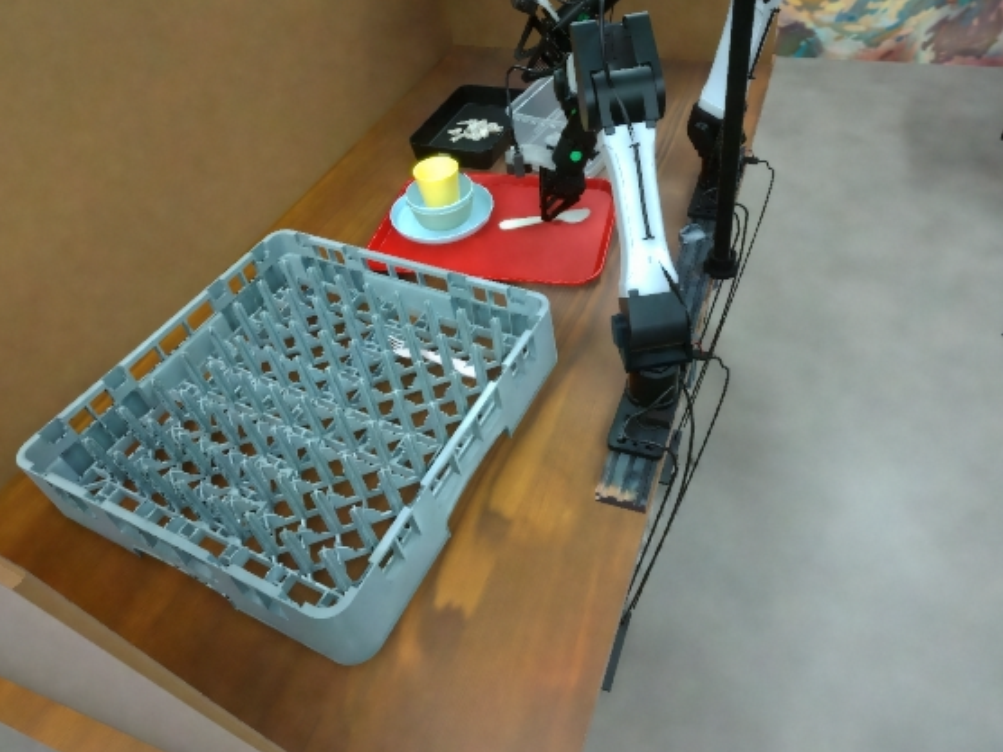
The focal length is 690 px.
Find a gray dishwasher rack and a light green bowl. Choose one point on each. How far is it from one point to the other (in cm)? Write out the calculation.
Gray dishwasher rack: at (65, 458), depth ~ 88.8 cm
Light green bowl: at (457, 220), depth ~ 120.0 cm
Difference across the image ~ 60.0 cm
Depth difference = 120.0 - 88.8 = 31.2 cm
Straight-line distance = sqrt(difference across the image**2 + depth difference**2) = sqrt(60.0**2 + 31.2**2) = 67.6 cm
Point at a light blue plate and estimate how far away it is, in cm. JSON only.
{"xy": [404, 217], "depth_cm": 126.2}
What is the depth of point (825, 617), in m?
1.45
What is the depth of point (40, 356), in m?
0.93
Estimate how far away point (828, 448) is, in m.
1.74
